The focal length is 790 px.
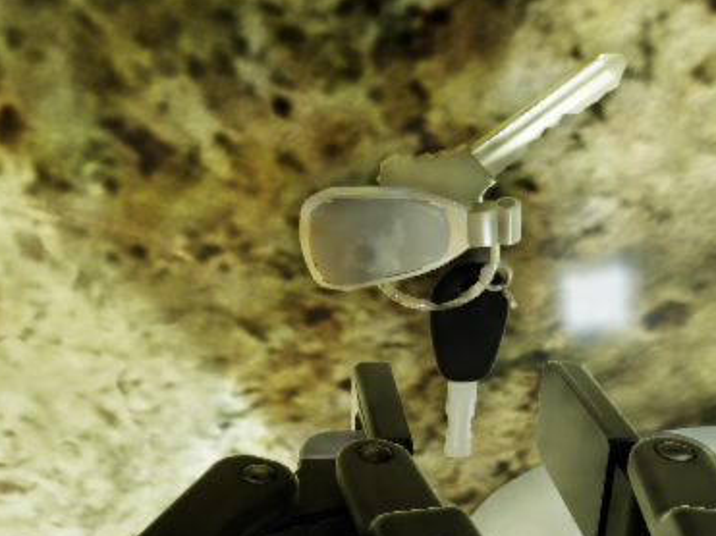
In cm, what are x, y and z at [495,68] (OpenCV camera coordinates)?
(2.5, -3.7, 15.3)

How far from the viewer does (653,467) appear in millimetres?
121

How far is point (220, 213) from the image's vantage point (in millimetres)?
167

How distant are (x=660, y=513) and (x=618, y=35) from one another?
3.38 inches

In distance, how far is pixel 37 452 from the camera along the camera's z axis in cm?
20.5

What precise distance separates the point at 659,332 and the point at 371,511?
0.358ft

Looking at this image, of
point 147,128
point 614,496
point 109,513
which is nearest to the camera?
point 614,496

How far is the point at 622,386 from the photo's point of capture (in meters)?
0.201

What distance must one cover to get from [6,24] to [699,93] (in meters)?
0.130

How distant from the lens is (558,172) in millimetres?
166

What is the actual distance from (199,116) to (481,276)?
0.067 metres

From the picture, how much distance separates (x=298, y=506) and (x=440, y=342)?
7.3 centimetres

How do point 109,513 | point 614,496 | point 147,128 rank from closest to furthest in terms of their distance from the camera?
point 614,496
point 147,128
point 109,513

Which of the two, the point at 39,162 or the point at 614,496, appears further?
the point at 39,162

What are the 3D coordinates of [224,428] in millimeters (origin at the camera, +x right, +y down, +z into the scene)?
(-35, 42, 203)

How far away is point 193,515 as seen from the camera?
10.4 centimetres

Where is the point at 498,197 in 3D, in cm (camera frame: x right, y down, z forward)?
(2.9, -1.4, 16.9)

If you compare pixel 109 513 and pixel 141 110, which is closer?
pixel 141 110

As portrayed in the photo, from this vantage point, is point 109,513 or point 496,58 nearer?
point 496,58

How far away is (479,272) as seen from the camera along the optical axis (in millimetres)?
173

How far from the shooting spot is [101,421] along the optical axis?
200mm

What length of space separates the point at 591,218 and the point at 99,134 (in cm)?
10.3

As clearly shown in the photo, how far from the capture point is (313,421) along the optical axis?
0.203m
